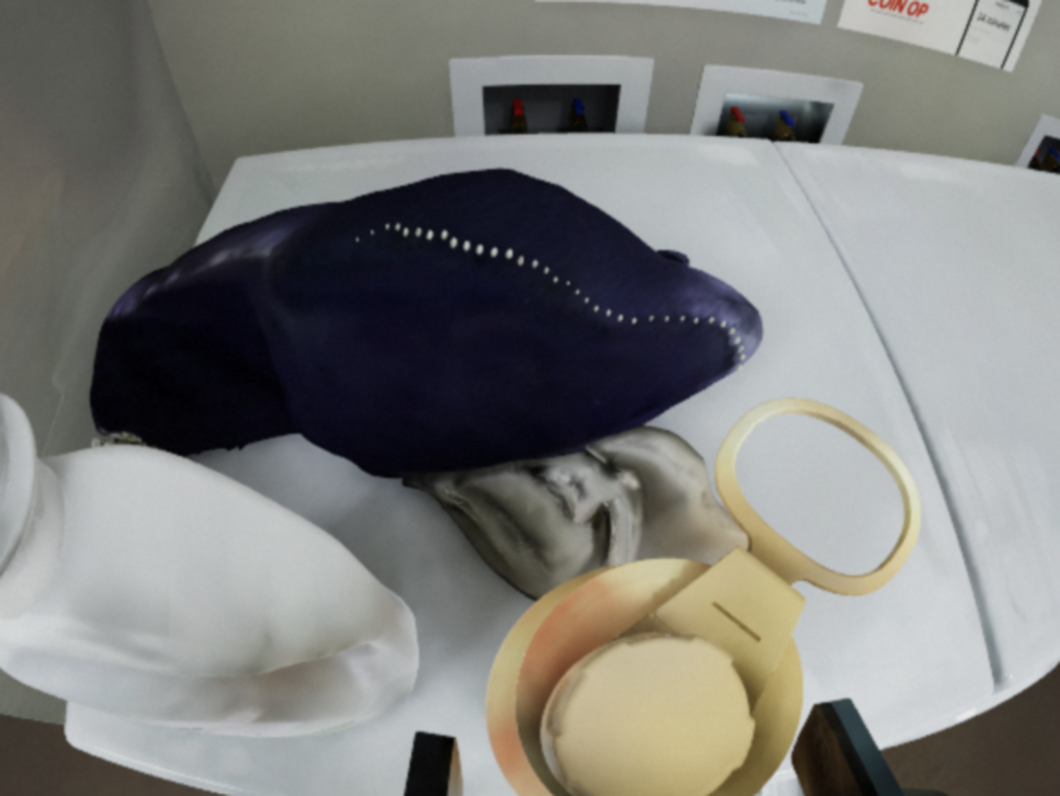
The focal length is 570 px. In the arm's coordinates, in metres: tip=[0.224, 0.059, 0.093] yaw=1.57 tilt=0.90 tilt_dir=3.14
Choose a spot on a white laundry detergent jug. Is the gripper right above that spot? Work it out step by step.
White laundry detergent jug: at (241, 596)
Where the gripper would land: (622, 725)
Offset right in the picture ≈ -0.106 m
Offset up in the picture ≈ 0.031 m
Picture right, in the arm's axes = (cos(yaw), sin(yaw)) = (cos(1.57), sin(1.57)) = (0.001, 1.000)
Picture up, in the arm's axes = (-sin(yaw), cos(yaw)) = (-1.000, 0.001)
Move = offset right × picture right + offset up × picture up = -0.106 × (0.001, 1.000) + 0.031 × (-1.000, 0.001) = (-0.031, -0.106) m
New position = tip + move = (0.224, 0.059) + (-0.031, -0.106) = (0.193, -0.047) m
Length of the move = √((-0.031)² + (-0.106)²) = 0.110 m
Lined up (within 0.02 m)? 0.110 ≥ 0.02, so no
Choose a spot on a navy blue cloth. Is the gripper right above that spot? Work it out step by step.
Navy blue cloth: at (243, 324)
Where the gripper would land: (622, 725)
Offset right in the picture ≈ -0.202 m
Offset up in the picture ≈ 0.216 m
Picture right, in the arm's axes = (cos(yaw), sin(yaw)) = (cos(1.57), sin(1.57)) = (0.001, 1.000)
Picture up, in the arm's axes = (-sin(yaw), cos(yaw)) = (-1.000, 0.001)
Move = offset right × picture right + offset up × picture up = -0.202 × (0.001, 1.000) + 0.216 × (-1.000, 0.001) = (-0.216, -0.202) m
New position = tip + move = (0.224, 0.059) + (-0.216, -0.202) = (0.008, -0.143) m
Length of the move = √((-0.216)² + (-0.202)²) = 0.296 m
Lined up (within 0.02 m)? 0.296 ≥ 0.02, so no
